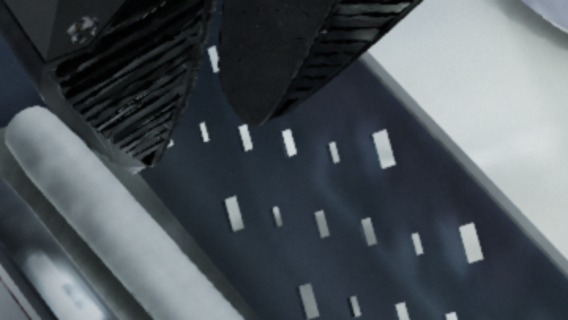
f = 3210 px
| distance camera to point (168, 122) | 17.8 in |
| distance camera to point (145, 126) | 17.7 in |
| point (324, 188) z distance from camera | 20.5 in |
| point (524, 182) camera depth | 23.0 in |
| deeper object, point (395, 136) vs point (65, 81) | Point (395, 136) |
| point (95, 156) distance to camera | 22.2 in |
